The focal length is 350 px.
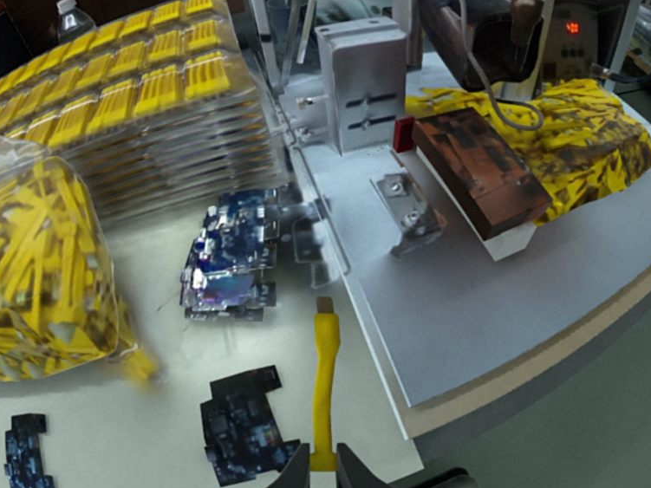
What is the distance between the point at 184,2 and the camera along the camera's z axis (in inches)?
11.95

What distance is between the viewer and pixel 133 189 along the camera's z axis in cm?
22.1

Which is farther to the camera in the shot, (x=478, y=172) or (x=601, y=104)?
(x=601, y=104)

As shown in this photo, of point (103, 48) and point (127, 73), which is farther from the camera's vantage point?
point (103, 48)

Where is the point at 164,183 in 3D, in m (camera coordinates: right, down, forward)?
(-0.115, -0.042, 0.231)

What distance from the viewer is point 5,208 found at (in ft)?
0.474

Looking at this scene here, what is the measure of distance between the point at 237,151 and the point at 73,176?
109 millimetres

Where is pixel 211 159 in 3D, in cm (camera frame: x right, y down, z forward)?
(-7.8, -5.8, 22.8)

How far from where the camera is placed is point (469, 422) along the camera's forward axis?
19.0 cm

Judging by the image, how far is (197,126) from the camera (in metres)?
0.199

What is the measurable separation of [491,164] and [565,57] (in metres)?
0.220

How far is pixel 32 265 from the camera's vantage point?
0.459 feet

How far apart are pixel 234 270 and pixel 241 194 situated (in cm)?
5.4

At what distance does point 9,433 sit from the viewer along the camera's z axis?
0.502ft

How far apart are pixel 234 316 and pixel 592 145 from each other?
0.289m

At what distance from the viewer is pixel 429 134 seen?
19.9cm

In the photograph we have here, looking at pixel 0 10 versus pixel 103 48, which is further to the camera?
pixel 0 10
